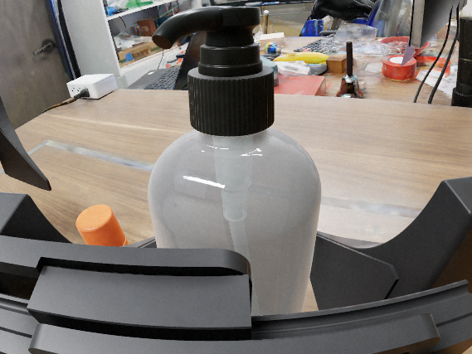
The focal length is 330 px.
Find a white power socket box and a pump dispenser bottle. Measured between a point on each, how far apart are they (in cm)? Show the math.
White power socket box: pixel (91, 82), depth ≈ 77.2 cm
Pump dispenser bottle: pixel (277, 195), depth ≈ 10.1 cm
Gap in the image plane ≈ 38.3 cm
Depth gap = 77.2 − 10.1 = 67.1 cm
Total distance = √(gap in the image plane² + depth gap²) = √(38.3² + 67.1²) = 77.3 cm
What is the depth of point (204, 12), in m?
0.09
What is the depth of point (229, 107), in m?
0.10
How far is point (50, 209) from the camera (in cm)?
39.2
